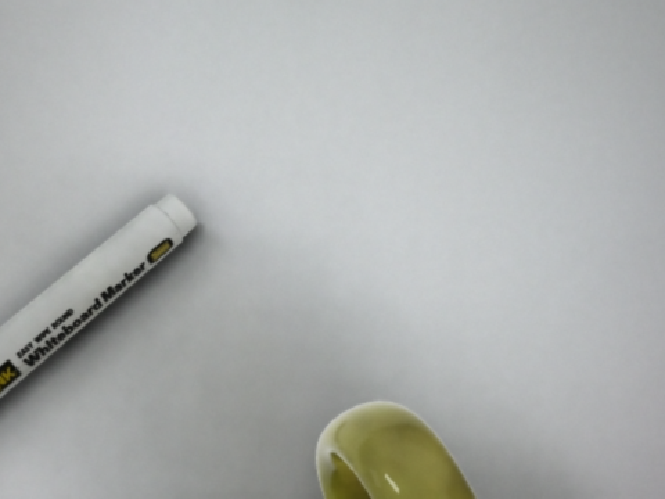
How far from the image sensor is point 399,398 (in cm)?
25.9

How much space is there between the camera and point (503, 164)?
29.1 cm

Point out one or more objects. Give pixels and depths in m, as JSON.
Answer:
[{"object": "whiteboard marker", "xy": [92, 284], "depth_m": 0.238}]

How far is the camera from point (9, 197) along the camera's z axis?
0.259m

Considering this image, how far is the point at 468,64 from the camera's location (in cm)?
30.2

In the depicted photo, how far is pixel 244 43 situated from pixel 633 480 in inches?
7.44

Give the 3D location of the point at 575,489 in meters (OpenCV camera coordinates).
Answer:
(0.074, 0.073, 0.259)

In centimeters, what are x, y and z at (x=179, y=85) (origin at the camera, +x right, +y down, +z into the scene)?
(-5.1, -5.5, 28.0)

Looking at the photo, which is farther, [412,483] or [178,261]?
[178,261]

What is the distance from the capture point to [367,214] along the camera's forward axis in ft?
0.908

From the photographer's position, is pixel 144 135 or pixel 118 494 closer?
pixel 118 494

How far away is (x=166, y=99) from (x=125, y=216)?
0.143 feet

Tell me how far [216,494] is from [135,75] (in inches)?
5.40

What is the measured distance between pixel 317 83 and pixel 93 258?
99 mm

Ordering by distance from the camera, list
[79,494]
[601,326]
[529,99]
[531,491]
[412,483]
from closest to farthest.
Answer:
1. [412,483]
2. [79,494]
3. [531,491]
4. [601,326]
5. [529,99]

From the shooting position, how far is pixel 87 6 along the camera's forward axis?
28.4 cm

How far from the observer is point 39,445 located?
23.7 centimetres

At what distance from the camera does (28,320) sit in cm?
23.2
